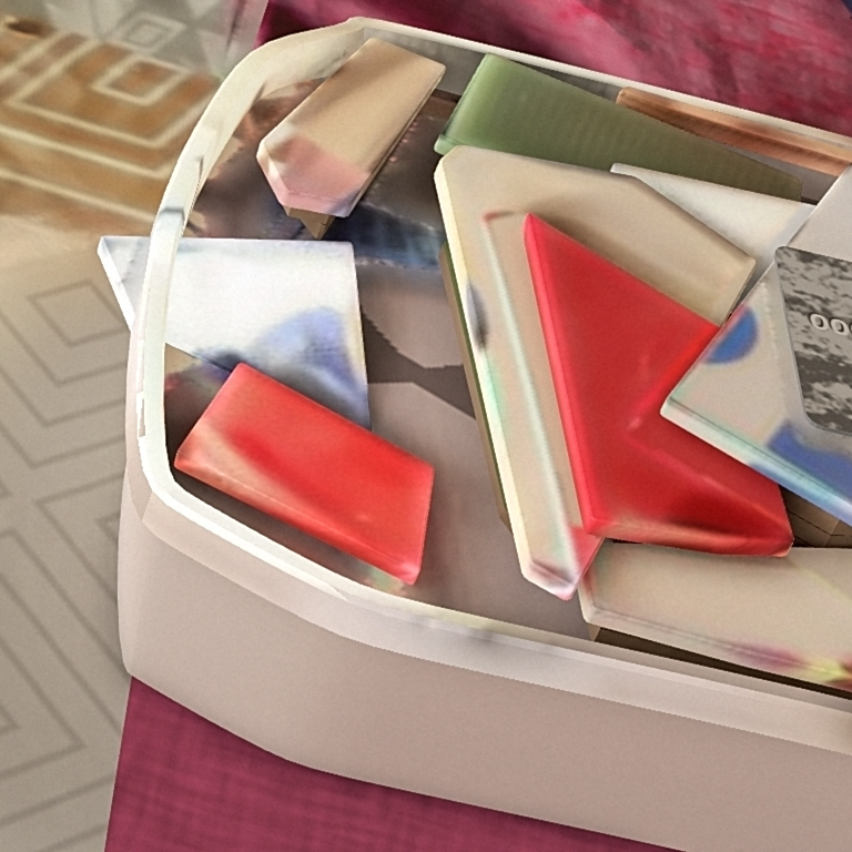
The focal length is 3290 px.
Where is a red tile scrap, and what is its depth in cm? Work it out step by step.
Position in the image: (287, 463)
Endpoints: (204, 412), (425, 523)
Size in pixels = √((425 - 204)² + (523 - 412)²) = 247 px
Real size ≈ 4.3 cm
Depth = focal length × real size / size in pixels = 3290 × 4.3 / 247 = 57.3 cm
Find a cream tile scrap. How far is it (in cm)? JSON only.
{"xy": [662, 244], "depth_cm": 62.4}
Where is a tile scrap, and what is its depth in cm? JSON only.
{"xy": [361, 102], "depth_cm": 64.1}
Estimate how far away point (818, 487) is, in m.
0.575
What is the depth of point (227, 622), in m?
0.566
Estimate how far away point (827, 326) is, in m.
0.608
